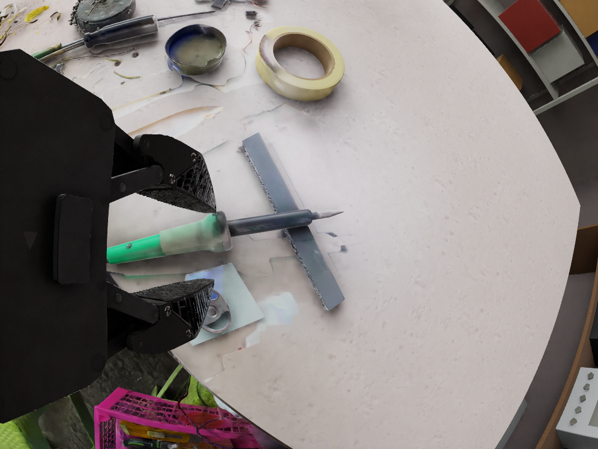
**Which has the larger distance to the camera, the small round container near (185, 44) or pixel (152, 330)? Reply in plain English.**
The small round container near (185, 44), I'd say.

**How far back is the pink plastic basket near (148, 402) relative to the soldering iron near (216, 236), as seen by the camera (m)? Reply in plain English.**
Around 0.220m, I think.

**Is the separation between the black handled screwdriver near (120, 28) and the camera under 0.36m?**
Yep.

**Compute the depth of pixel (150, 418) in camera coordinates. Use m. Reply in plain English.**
0.440m.

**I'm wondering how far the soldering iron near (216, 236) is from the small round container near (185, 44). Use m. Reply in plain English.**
Close to 0.216m.

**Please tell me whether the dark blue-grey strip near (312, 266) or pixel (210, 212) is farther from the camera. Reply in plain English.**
I'd go with the dark blue-grey strip near (312, 266).

